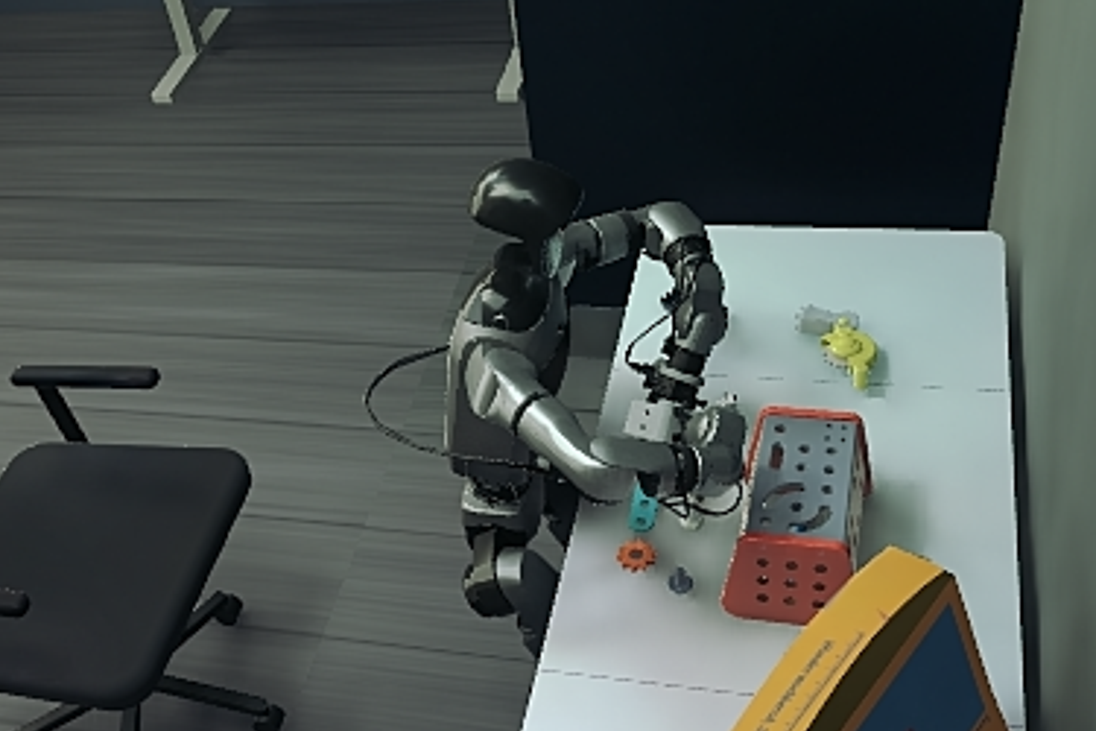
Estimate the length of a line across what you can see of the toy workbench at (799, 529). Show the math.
True size ≈ 29.2 cm
Edges: (783, 622), (821, 409)
Size in pixels = √((821 − 783)² + (622 − 409)²) = 216 px
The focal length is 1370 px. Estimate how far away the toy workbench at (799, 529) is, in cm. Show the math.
Distance = focal length × true size / size in pixels = 1370 × 29.2 / 216 = 185.2 cm
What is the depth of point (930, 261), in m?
2.279
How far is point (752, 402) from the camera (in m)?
2.112
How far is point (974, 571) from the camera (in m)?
1.818
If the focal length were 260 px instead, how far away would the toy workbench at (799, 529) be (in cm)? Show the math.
Distance = focal length × true size / size in pixels = 260 × 29.2 / 216 = 35.1 cm
